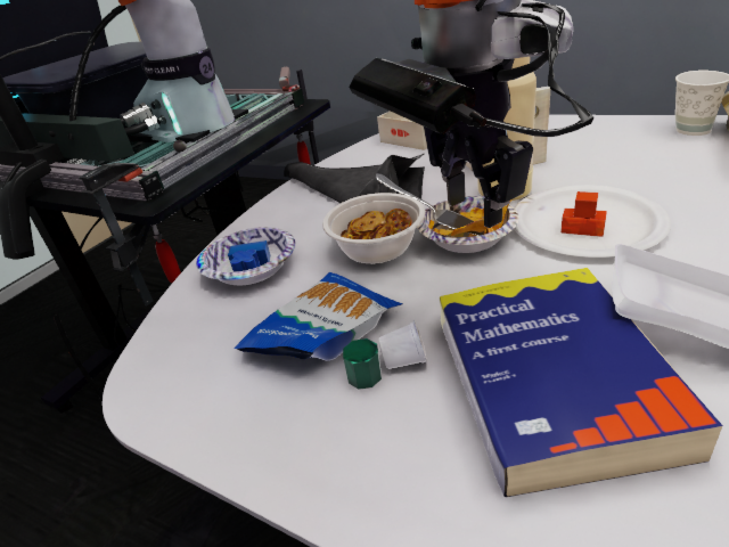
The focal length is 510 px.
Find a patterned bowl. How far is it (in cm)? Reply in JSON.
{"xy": [214, 262], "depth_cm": 80.9}
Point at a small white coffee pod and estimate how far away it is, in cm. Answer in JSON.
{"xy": [396, 342], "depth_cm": 55.9}
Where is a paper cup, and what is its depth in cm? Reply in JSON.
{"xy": [690, 107], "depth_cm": 95.9}
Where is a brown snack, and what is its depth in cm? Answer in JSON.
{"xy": [365, 228], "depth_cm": 79.5}
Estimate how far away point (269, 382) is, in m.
0.59
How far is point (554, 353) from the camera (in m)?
0.50
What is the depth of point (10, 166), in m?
0.98
